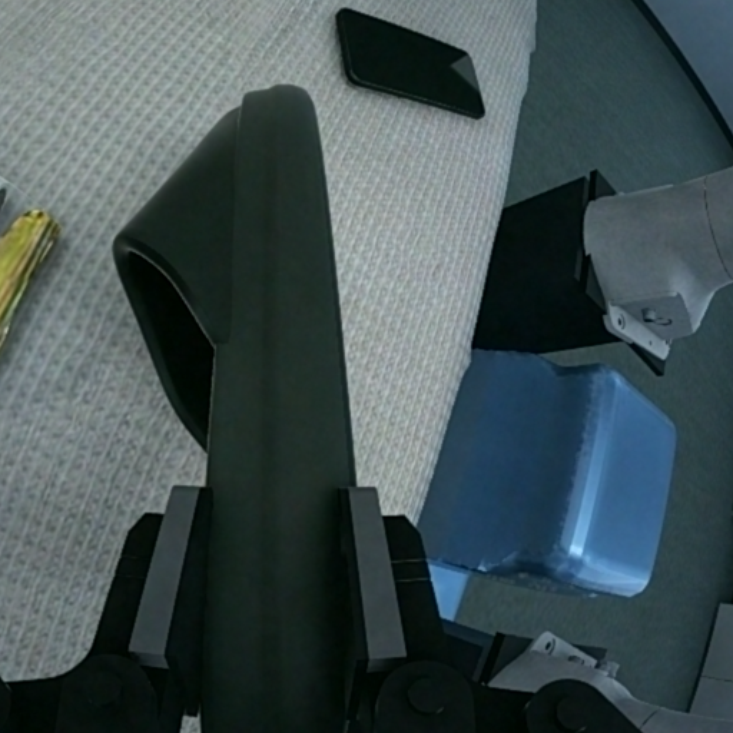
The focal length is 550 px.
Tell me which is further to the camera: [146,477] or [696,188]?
[696,188]

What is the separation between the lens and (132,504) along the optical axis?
0.266 metres

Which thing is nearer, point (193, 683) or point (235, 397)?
point (193, 683)

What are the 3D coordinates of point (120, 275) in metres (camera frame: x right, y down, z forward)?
(-0.073, -0.027, 0.150)

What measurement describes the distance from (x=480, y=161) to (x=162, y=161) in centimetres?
28.5

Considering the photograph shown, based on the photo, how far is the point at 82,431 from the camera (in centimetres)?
25.4

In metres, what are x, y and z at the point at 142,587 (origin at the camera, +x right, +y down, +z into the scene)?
(-0.034, 0.035, 0.076)

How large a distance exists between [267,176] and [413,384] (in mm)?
252

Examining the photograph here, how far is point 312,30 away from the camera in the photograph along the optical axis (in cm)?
36.3

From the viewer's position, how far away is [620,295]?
53.0cm

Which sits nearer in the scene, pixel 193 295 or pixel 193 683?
pixel 193 683

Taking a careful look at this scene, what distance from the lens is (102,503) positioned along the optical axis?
0.841 feet

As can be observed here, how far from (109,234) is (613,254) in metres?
0.473

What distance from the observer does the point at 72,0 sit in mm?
255

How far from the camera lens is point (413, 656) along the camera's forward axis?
7.1 centimetres

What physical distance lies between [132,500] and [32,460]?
5.7cm

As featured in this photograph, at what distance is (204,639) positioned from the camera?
0.271 feet

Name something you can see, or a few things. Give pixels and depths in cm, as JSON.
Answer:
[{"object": "black smartphone", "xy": [433, 75], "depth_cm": 42.3}]
